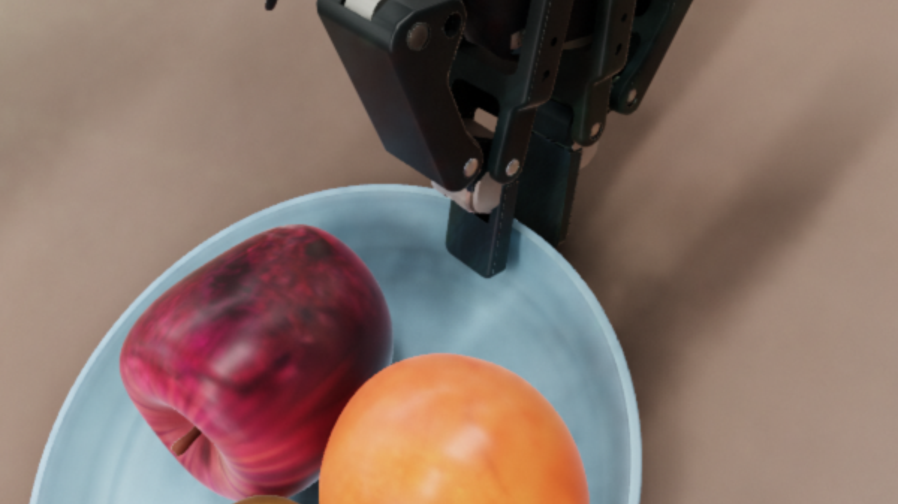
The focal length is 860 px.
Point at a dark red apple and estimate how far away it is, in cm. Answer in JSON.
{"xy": [234, 392], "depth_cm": 22.1}
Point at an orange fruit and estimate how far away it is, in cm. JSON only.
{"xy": [446, 473], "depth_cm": 20.2}
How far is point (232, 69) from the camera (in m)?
0.39
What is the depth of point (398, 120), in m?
0.21
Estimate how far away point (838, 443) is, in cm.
24.9
